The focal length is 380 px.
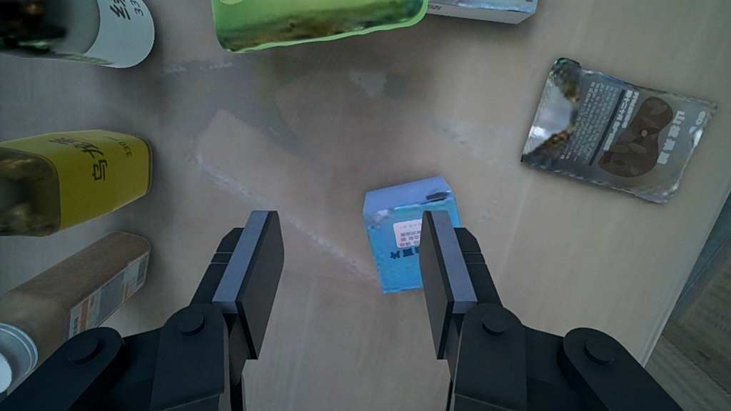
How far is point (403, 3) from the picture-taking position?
0.22 meters

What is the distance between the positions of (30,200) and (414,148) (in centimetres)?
28.6

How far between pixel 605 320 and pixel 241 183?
0.39 metres

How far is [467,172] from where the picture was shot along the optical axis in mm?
358

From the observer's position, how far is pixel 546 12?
1.041 ft

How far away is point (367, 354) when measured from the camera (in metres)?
0.42

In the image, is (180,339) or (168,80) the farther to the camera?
(168,80)

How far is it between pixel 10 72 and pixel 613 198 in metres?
0.57

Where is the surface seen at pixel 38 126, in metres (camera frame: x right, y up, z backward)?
(-0.311, 0.075, -0.364)

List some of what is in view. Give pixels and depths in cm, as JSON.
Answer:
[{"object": "flat foil packet", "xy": [577, 105], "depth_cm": 32.0}, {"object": "bottle", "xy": [77, 162], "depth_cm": 27.3}]

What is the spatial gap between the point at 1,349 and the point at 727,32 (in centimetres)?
58.2

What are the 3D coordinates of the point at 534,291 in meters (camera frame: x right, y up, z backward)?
(0.172, -0.088, -0.389)

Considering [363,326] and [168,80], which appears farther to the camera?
[363,326]

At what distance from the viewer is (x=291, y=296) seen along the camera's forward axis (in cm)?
40.3

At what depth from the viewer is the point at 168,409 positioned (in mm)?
61

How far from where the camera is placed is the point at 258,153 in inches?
14.25

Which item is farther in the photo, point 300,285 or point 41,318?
point 300,285

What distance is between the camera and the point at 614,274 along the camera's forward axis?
38.0 centimetres
